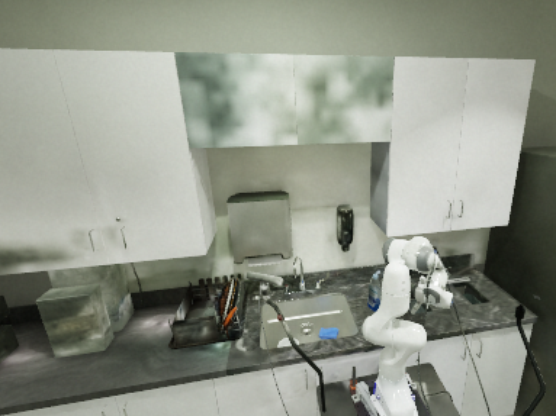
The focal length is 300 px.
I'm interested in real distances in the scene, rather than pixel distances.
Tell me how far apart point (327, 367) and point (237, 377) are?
0.440m

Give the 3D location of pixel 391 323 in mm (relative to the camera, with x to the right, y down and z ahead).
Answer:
(456, 462, 1125)

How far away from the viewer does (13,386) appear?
1.610 meters

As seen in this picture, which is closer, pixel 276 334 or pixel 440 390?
pixel 440 390

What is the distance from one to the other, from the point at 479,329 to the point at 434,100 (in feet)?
4.171

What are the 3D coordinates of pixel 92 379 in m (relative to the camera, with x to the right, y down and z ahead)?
(-0.812, 0.776, 1.573)

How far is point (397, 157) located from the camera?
145.8 centimetres

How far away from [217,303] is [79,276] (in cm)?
71.2

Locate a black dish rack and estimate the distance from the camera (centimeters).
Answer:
(186,321), 166.4 centimeters

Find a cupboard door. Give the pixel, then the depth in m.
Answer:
[415,132], 1.418 m

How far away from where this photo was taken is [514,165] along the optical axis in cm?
146.9

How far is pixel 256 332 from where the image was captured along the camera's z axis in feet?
5.561

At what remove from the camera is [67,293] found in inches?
65.61

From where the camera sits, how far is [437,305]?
4.486ft

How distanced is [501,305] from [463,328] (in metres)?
0.369

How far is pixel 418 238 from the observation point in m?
1.175

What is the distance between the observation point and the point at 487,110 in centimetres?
137.8

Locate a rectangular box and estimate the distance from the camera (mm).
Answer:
(92, 318), 1675 mm

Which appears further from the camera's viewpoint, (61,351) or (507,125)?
(61,351)

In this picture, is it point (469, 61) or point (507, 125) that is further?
point (507, 125)
